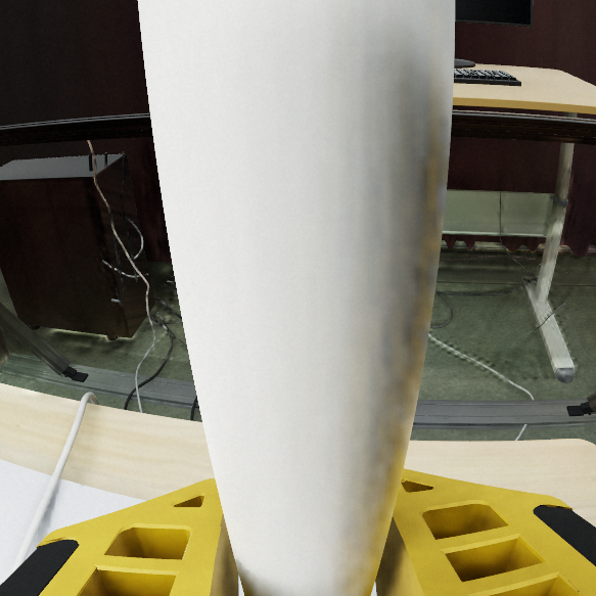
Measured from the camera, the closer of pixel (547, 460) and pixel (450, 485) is pixel (450, 485).
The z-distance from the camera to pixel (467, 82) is 1021 mm.
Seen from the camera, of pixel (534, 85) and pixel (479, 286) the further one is pixel (479, 286).
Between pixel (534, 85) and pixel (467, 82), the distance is 181 mm.
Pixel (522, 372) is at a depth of 1300 mm.
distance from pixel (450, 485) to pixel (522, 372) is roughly 1377 mm
